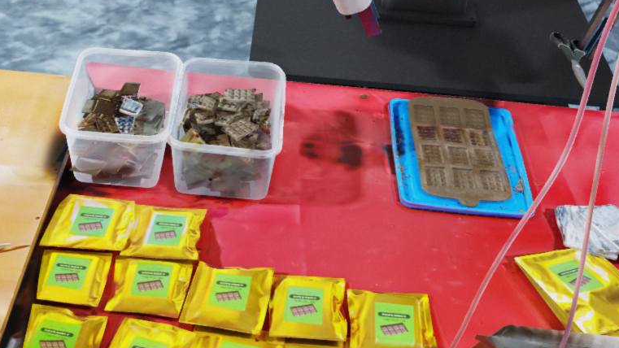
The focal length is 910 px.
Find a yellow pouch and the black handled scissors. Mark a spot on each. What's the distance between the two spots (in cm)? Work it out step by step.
Yellow pouch: at (103, 234), depth: about 101.8 cm
Black handled scissors: at (575, 65), depth: about 115.0 cm
Offset across the image: about 61.3 cm
Depth offset = 115.0 - 101.8 = 13.2 cm
Total distance = sqrt(offset across the image^2 + depth offset^2) = sqrt(61.3^2 + 13.2^2) = 62.7 cm
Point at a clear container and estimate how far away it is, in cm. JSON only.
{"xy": [128, 155], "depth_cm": 107.1}
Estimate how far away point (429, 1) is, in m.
1.537
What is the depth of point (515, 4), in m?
1.612
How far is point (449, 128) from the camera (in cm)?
122.6
